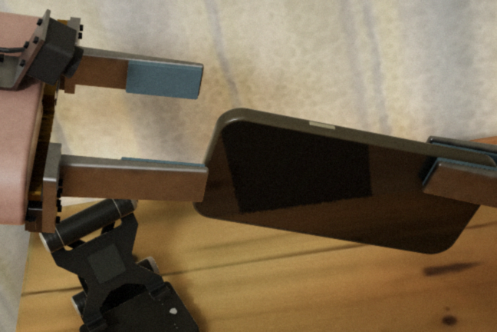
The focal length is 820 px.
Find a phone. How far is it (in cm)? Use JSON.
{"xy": [334, 203], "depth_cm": 48.0}
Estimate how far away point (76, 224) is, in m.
0.70
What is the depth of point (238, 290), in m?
0.78
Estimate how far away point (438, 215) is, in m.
0.49
